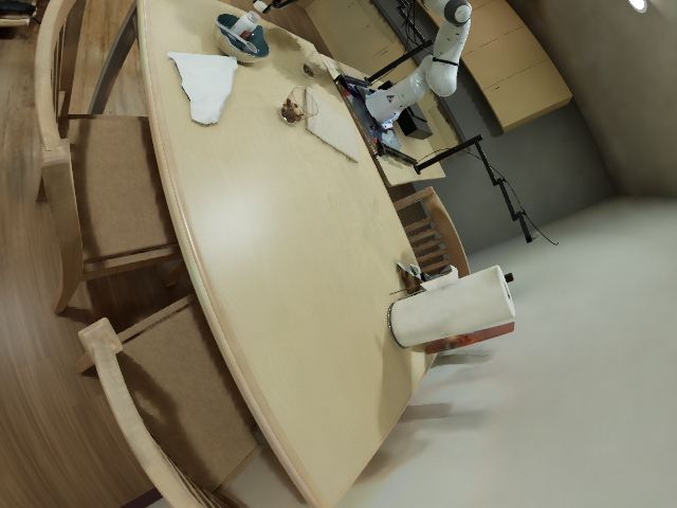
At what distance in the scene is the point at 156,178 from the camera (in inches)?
27.88

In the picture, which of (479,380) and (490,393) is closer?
(490,393)

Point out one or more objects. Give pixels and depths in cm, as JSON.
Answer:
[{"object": "wooden dining chair", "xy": [104, 181], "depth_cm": 58.1}, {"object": "white napkin", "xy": [216, 84], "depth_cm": 52.9}, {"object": "reddish-brown package", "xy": [467, 338], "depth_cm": 77.0}, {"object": "white paper towel roll", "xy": [465, 294], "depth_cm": 61.5}]

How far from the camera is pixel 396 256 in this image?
2.929ft

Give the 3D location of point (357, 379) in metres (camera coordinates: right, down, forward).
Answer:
(0.037, 0.251, 0.572)

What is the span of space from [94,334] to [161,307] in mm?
961

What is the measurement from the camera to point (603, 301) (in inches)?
31.08

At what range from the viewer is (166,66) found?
1.452 feet

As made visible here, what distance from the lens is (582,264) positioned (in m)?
1.240

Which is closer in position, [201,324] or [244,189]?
[244,189]

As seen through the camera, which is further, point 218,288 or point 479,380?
point 479,380

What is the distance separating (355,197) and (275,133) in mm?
290

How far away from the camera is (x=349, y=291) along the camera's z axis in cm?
65.4

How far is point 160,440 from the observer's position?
1.615ft

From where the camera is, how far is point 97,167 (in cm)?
57.2

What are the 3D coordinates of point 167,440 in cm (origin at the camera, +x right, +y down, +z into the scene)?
(-37.7, 41.2, 50.5)

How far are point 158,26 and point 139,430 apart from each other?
2.372 feet

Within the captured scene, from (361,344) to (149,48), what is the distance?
0.758m
